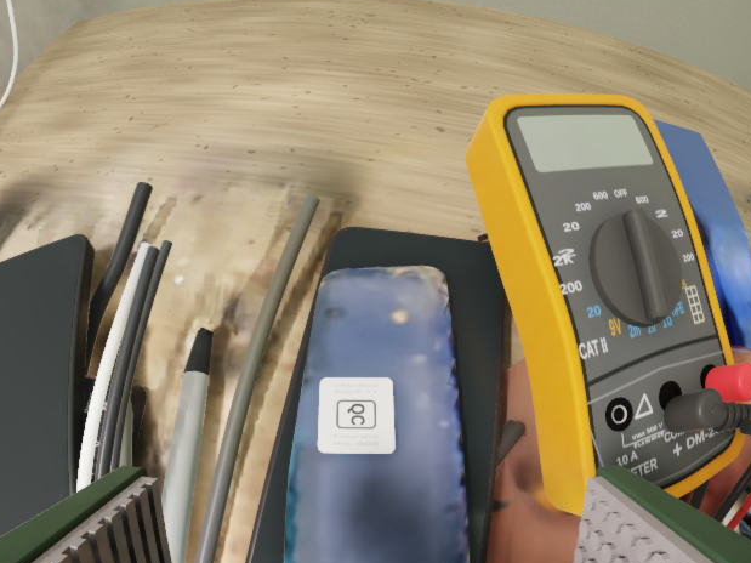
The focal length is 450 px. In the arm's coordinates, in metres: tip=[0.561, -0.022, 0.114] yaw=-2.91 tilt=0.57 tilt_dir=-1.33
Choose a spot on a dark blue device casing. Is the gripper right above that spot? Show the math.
Dark blue device casing: pixel (387, 544)
Spot straight below the gripper: (371, 543)
Offset right in the image ≈ 0.005 m
Offset up in the image ≈ 0.000 m
Image right, in the arm's axes = (cos(yaw), sin(yaw)) = (cos(-2.91), sin(-2.91)) = (-0.973, -0.230)
Image up, in the arm's axes = (-sin(yaw), cos(yaw)) = (0.230, -0.973)
Move = offset right * image right + offset up * image up = 0.005 * (-0.973, -0.230) + 0.000 * (0.230, -0.973) = (-0.005, -0.001) m
Goal = tip + move = (0.561, -0.022) + (-0.005, -0.001) = (0.556, -0.023) m
Length of the move = sqrt((-0.005)^2 + (-0.001)^2) = 0.005 m
Lined up (within 0.02 m)? 0.005 < 0.02, so yes
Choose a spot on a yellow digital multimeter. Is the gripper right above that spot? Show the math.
Yellow digital multimeter: pixel (555, 181)
Spot straight below the gripper: (371, 543)
Offset right in the image ≈ 0.060 m
Offset up in the image ≈ 0.101 m
Image right, in the arm's axes = (cos(yaw), sin(yaw)) = (cos(-2.91), sin(-2.91)) = (-0.973, -0.230)
Image up, in the arm's axes = (-sin(yaw), cos(yaw)) = (0.230, -0.973)
Move = offset right * image right + offset up * image up = 0.060 * (-0.973, -0.230) + 0.101 * (0.230, -0.973) = (-0.035, -0.112) m
Goal = tip + move = (0.561, -0.022) + (-0.035, -0.112) = (0.526, -0.134) m
Length of the move = sqrt((-0.035)^2 + (-0.112)^2) = 0.117 m
Lined up (within 0.02 m)? 0.117 >= 0.02, so no
